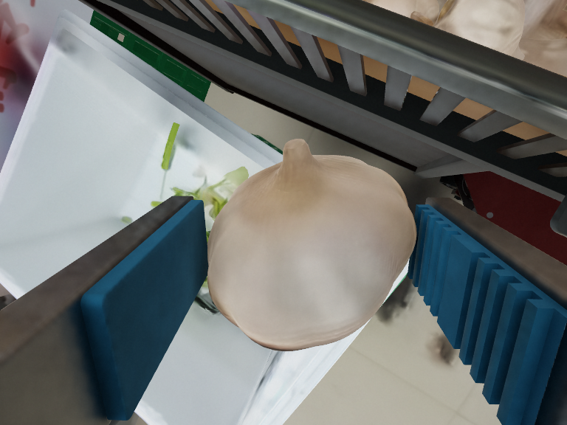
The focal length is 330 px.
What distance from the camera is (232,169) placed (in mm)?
726

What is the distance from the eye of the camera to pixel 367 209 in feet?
0.240

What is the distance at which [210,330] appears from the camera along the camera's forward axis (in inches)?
27.04

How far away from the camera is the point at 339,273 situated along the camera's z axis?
68mm

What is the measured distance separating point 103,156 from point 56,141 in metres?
0.107

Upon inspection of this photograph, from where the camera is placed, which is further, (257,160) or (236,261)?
(257,160)

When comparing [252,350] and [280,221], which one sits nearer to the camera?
[280,221]

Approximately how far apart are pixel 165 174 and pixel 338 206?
0.771m

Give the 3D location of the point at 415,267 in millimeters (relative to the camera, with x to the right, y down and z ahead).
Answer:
(33, 14, 82)

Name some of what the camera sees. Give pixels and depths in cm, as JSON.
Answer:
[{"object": "garlic bulb", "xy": [348, 218], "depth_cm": 7.1}, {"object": "green stalk", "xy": [167, 147], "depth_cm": 75.0}]

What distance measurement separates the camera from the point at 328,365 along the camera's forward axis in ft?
1.345

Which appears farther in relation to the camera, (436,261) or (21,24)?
(21,24)

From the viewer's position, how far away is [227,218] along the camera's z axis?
3.24 inches

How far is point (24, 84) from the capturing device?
1.948 ft

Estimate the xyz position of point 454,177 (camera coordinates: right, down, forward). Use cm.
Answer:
(40.2, -8.3, 76.7)

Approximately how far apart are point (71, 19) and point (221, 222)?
0.574 m

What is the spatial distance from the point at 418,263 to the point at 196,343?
0.651 meters

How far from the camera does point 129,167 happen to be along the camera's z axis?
75.3 cm
